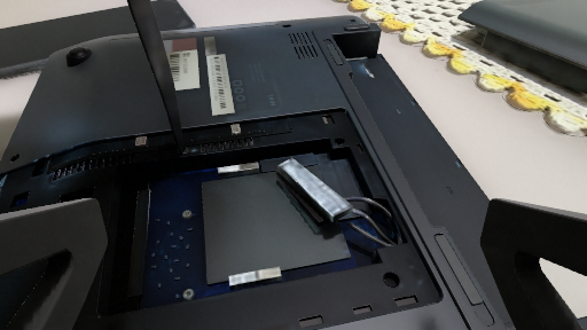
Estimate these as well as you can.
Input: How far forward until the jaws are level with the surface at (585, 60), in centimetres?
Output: 18
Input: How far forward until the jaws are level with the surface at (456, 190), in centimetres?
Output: 9
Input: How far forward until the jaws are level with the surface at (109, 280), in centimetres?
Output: 3
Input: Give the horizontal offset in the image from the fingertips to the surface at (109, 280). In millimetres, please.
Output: left 72
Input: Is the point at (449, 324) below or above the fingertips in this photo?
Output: below
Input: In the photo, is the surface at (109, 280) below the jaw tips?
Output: yes
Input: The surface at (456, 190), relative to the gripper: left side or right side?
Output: right
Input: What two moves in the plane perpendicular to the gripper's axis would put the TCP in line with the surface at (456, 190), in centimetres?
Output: right 8 and down 4
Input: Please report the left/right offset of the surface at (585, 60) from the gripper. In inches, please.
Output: right 8
